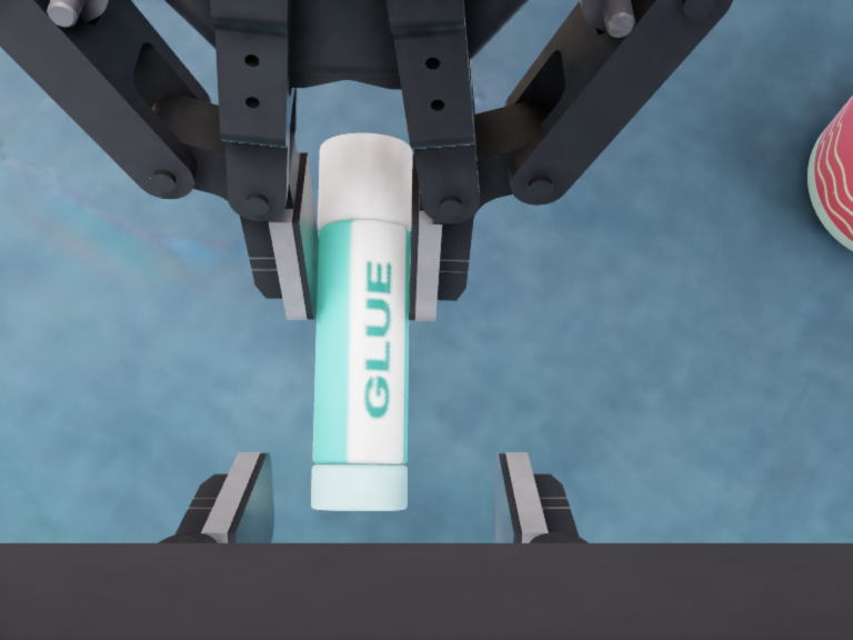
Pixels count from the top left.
**Question:** does the glue stick @ 368,401 fall within 0.01 m of gripper tips
Answer yes or no.
**Answer:** No.

**Question:** How far must you still advance to be level with the surface at 7,447? Answer in metres.
**Answer:** 0.157 m.

**Question:** wrist cam: the surface at 682,169 above or below the jaws' center line, how far
Answer in metres.
**Answer:** Up by 0.040 m.

**Question:** Please report the distance between the lens and the surface at 682,169. Answer in metres.
**Answer:** 0.401 m.

**Question:** fingertips to the surface at 695,312, forward component along the gripper's axis only? Answer in metres.
**Answer:** 0.186 m.

**Question:** How far is the surface at 7,447 laterally from where the fingertips are? Answer in metres.
**Answer:** Left by 0.165 m.

**Question:** Is the target, the surface at 695,312, left or right of where the fingers are?
**Answer:** Right.

